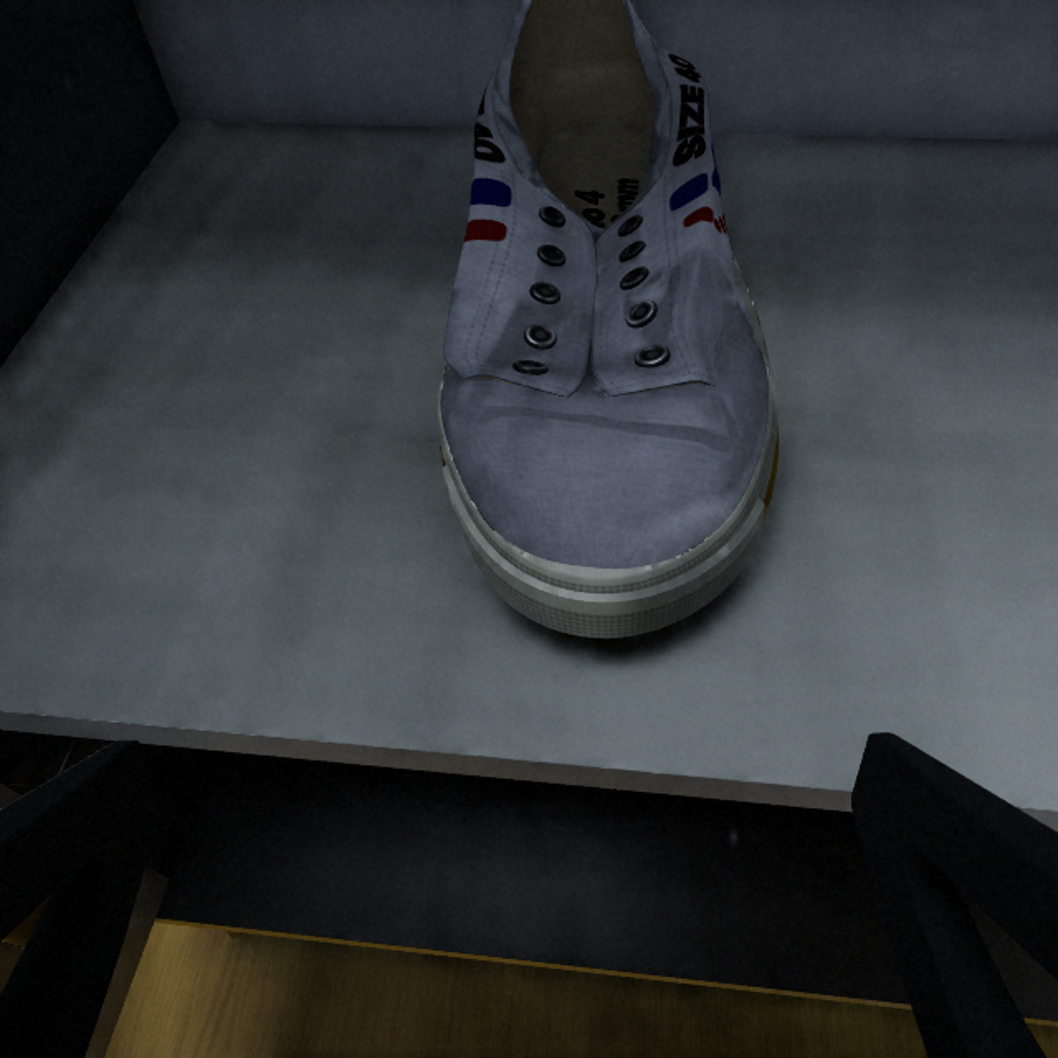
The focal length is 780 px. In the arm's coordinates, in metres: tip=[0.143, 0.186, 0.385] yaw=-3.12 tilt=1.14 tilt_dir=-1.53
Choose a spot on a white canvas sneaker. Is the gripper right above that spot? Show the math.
White canvas sneaker: pixel (665, 442)
Spot straight below the gripper: (546, 1021)
Error right in the image ≈ 0.035 m
Error up in the image ≈ 0.087 m
Image right, in the arm's axes = (cos(yaw), sin(yaw)) = (cos(-3.12), sin(-3.12)) = (-1.000, -0.022)
Image up, in the arm's axes = (-sin(yaw), cos(yaw)) = (0.022, -1.000)
Move = error right × image right + error up × image up = 0.035 × (-1.000, -0.022) + 0.087 × (0.022, -1.000) = (-0.033, -0.088) m
Goal = tip + move = (0.143, 0.186) + (-0.033, -0.088) = (0.110, 0.098) m
Length of the move = √((-0.033)² + (-0.088)²) = 0.094 m
Lined up (within 0.02 m)? 0.094 ≥ 0.02, so no
